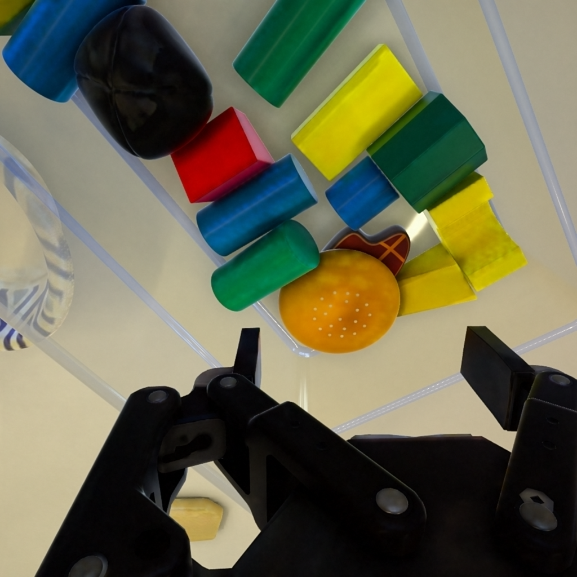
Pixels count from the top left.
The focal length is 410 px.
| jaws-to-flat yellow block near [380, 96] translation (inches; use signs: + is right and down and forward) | 0.6, -3.8, 2.1 |
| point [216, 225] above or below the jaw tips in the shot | above |
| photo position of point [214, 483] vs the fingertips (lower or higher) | lower |
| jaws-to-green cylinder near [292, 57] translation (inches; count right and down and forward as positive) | -1.1, -4.4, 1.6 |
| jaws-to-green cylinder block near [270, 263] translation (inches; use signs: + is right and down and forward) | -1.5, -0.7, 1.9 |
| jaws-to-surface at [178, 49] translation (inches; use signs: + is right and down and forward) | -2.8, -4.4, 1.1 |
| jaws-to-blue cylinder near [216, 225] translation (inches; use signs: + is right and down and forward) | -2.6, -1.5, 2.2 |
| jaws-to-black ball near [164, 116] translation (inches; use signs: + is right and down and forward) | -3.1, -3.4, 0.9 |
